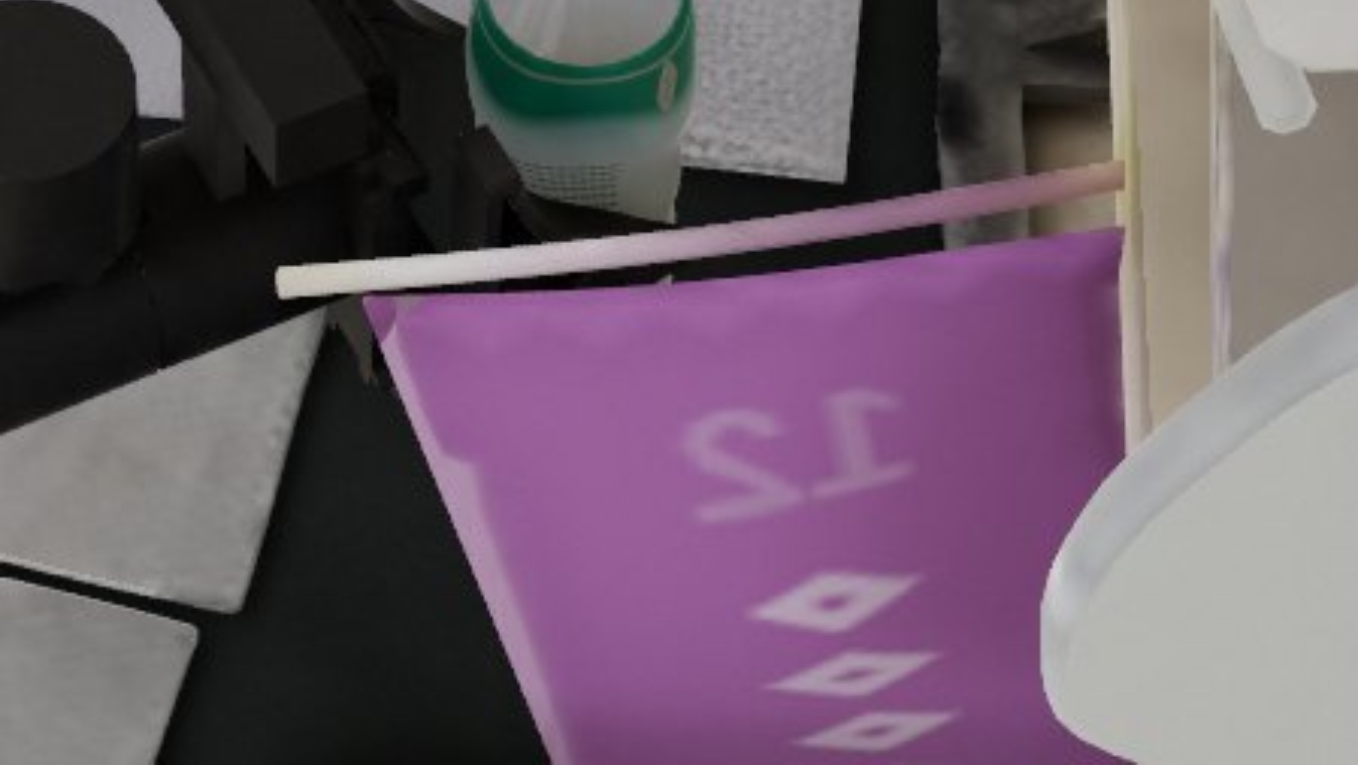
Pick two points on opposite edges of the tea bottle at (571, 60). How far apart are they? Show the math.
True size ≈ 6.2 cm
Opposite edges: (466, 42), (698, 82)
Apparent size = √((698 − 466)² + (82 − 42)²) = 235 px
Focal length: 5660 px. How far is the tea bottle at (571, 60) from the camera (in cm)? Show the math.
Distance from the camera = focal length × true size ÷ apparent size = 5660 × 6.2 ÷ 235 = 149.3 cm
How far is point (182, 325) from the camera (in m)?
1.454
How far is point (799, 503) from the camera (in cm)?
107.9
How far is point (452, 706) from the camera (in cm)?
155.3
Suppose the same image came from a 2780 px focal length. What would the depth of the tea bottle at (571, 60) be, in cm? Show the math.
Distance from the camera = focal length × true size ÷ apparent size = 2780 × 6.2 ÷ 235 = 73.3 cm
